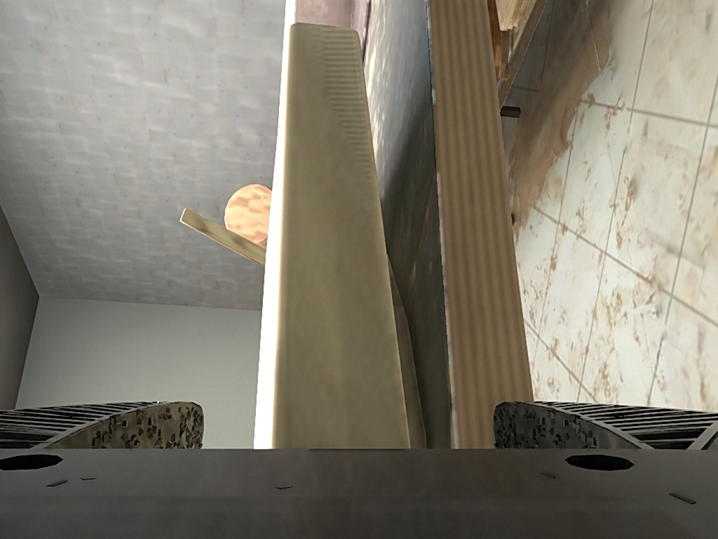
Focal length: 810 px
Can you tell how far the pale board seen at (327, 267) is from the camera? ~163 mm
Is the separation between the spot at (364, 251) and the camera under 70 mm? nope
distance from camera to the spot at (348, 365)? ~143 mm
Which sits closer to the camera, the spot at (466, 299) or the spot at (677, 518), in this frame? the spot at (677, 518)
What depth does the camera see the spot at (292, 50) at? ~240 mm
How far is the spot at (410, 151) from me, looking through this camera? ~284 mm
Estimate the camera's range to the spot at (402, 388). ~143 mm
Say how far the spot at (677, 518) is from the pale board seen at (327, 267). ~137 mm
